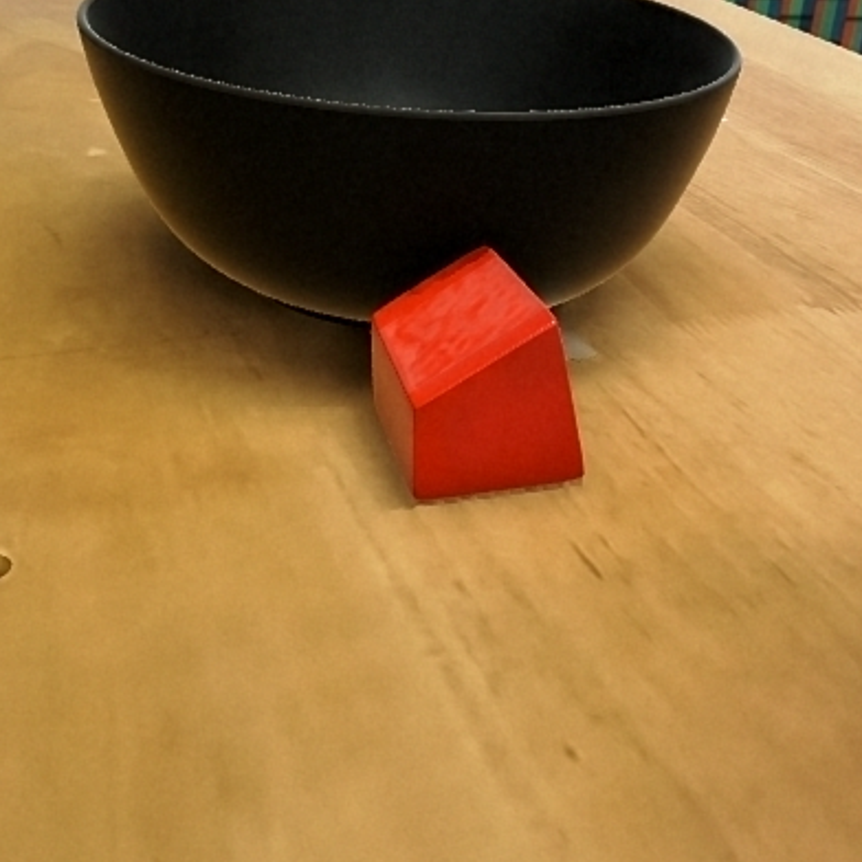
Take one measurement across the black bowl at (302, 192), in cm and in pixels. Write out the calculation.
Physical size ≈ 13.9 cm
Edge pixels: (119, 142), (712, 142)
Size in pixels = 712 - 119 = 593 px
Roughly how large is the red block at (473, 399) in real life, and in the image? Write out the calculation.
Physical size ≈ 5.0 cm
Edge pixels: (449, 266), (490, 492)
Size in pixels = √((490 - 449)² + (492 - 266)²) = 230 px
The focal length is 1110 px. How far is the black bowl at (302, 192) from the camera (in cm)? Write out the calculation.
Depth = focal length · physical size / size in pixels = 1110 · 13.9 / 593 = 26.0 cm
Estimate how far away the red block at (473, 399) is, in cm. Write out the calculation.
Depth = focal length · physical size / size in pixels = 1110 · 5.0 / 230 = 24.1 cm
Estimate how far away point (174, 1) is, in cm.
32.7
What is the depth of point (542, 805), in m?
0.163
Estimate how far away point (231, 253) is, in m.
0.263
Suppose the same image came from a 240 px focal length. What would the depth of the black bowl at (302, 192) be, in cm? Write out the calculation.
Depth = focal length · physical size / size in pixels = 240 · 13.9 / 593 = 5.6 cm
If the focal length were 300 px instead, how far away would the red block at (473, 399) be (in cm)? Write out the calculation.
Depth = focal length · physical size / size in pixels = 300 · 5.0 / 230 = 6.5 cm
